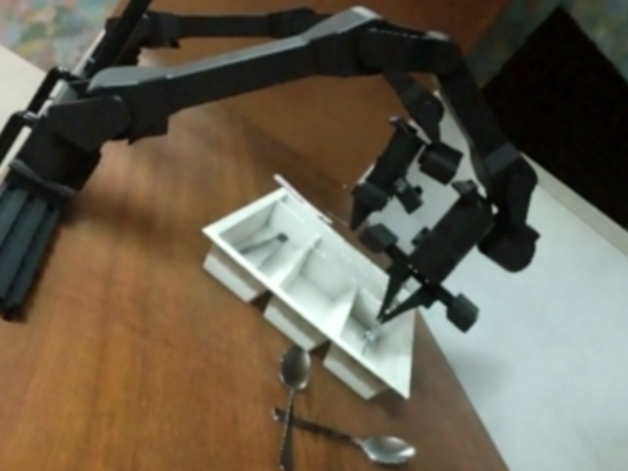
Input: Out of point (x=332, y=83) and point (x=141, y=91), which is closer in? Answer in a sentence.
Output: Measured from the camera, the closer of point (x=332, y=83) and point (x=141, y=91) is point (x=141, y=91).
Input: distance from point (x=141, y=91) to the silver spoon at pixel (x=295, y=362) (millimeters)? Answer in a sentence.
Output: The real-world distance between point (x=141, y=91) and the silver spoon at pixel (x=295, y=362) is approximately 346 millimetres.
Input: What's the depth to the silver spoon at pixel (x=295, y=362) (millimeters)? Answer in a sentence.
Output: The range from the camera to the silver spoon at pixel (x=295, y=362) is 725 millimetres.
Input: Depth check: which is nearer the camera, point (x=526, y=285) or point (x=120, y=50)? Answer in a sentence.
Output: Of point (x=526, y=285) and point (x=120, y=50), the lower depth value goes to point (x=120, y=50).
